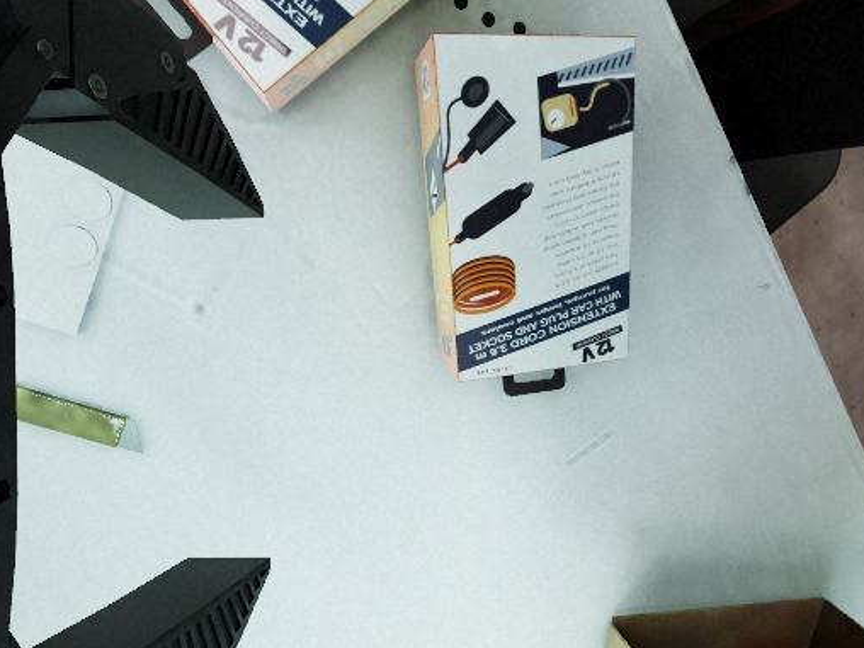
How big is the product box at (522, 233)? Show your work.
Actual size ≈ 18.2 cm
Opposite edges: (519, 396), (526, 34)
Size in pixels = √((526 - 519)² + (396 - 34)²) = 362 px
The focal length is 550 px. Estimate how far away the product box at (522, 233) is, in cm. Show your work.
Distance = focal length · actual size / size in pixels = 550 · 18.2 / 362 = 27.7 cm
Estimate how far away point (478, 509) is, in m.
0.374
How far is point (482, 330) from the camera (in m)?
0.285
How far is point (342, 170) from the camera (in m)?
0.292
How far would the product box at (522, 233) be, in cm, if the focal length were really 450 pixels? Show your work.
Distance = focal length · actual size / size in pixels = 450 · 18.2 / 362 = 22.6 cm
